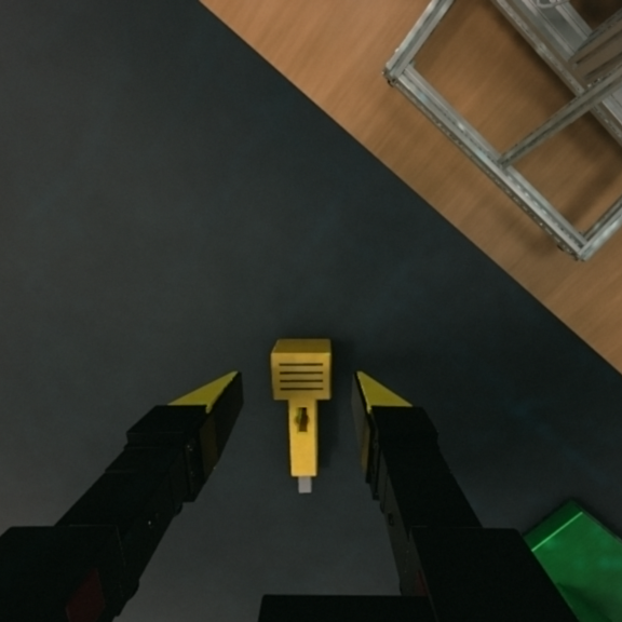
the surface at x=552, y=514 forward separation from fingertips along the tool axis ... 20 mm
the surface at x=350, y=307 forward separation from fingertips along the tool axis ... 21 mm
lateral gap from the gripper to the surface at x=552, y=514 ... 166 mm right
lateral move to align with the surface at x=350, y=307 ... 26 mm right
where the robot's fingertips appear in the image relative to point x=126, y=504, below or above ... above
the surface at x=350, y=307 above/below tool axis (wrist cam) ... 33 mm up
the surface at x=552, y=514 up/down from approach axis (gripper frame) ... 111 mm down
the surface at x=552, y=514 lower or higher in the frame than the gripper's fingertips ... lower
